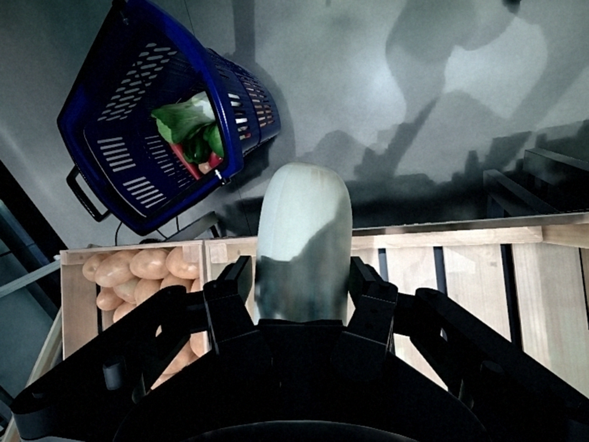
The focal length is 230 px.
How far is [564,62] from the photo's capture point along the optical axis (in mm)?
473

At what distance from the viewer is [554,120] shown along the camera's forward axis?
51.4 centimetres

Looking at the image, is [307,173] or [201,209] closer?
[307,173]

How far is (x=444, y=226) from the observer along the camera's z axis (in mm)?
204

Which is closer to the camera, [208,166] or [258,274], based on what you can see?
[258,274]

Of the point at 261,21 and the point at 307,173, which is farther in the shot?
the point at 261,21

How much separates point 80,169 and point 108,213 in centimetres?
12.5

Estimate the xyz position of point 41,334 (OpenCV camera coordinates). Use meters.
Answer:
(-1.442, 0.644, 1.332)

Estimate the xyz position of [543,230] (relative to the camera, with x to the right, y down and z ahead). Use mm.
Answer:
(284, 11, 267)

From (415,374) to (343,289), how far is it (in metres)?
0.06

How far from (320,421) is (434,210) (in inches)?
30.27

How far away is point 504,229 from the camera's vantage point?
28.1 centimetres

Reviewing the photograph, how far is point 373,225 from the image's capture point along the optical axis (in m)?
0.77

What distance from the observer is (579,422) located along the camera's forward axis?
5.0 cm

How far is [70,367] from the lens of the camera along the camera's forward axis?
6.4 centimetres

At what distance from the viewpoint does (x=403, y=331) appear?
0.10 metres

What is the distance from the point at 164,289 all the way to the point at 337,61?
27.09 inches
